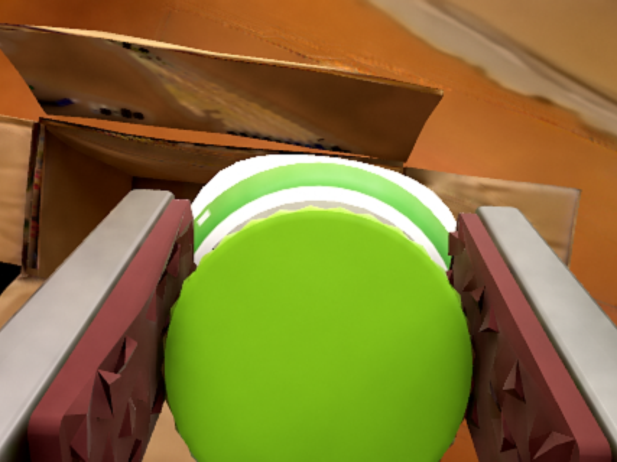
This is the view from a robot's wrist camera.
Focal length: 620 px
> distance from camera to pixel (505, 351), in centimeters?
Approx. 5.2 centimeters
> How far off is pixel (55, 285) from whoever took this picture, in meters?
Approx. 0.053 meters
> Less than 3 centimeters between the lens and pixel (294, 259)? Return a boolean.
False
